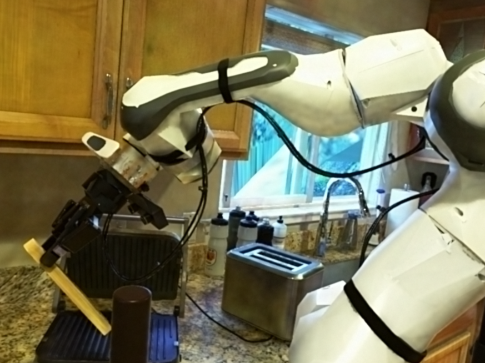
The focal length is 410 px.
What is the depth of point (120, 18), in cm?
94.0
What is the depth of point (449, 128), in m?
0.404
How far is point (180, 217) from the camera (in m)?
1.188
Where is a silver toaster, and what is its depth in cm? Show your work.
Location: (265, 293)
Edge pixels: (249, 324), (283, 250)
Span in pixels = sqrt((283 - 249)^2 + (324 - 250)^2) = 81 px
Real span ≈ 24.3 cm
Depth = focal length * real span / span in pixels = 410 * 24.3 / 81 = 123.0 cm
